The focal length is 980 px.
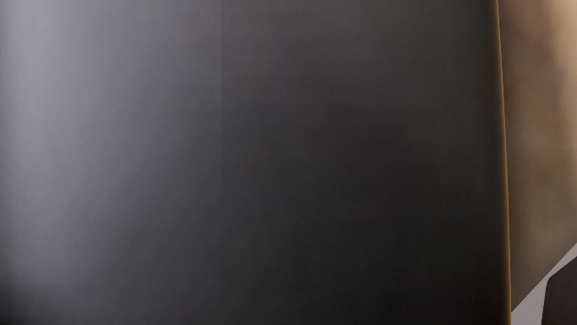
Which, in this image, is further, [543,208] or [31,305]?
[543,208]

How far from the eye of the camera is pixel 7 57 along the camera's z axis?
0.105m

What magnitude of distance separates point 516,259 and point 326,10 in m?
0.054

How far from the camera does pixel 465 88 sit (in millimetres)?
106

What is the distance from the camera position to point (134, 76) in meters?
0.103

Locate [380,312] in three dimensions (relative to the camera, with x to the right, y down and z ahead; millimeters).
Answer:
(9, 15, 101)

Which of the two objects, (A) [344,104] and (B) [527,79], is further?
(B) [527,79]

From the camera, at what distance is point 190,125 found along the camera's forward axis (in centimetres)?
10.2

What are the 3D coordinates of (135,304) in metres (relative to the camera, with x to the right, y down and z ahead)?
(-0.016, 0.015, 0.101)

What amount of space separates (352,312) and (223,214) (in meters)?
0.017

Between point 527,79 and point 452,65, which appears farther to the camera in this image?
point 527,79

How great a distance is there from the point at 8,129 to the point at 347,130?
36 millimetres

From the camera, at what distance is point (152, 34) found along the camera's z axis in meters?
0.104

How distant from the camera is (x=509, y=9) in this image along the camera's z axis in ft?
0.461

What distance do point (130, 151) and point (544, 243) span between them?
0.216 feet

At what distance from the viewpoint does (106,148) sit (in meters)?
0.103

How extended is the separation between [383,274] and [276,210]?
0.51 inches

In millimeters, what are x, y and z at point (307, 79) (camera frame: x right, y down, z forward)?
(2, -9, 103)

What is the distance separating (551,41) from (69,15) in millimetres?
70

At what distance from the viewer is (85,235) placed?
0.334 feet

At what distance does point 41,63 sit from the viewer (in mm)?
104
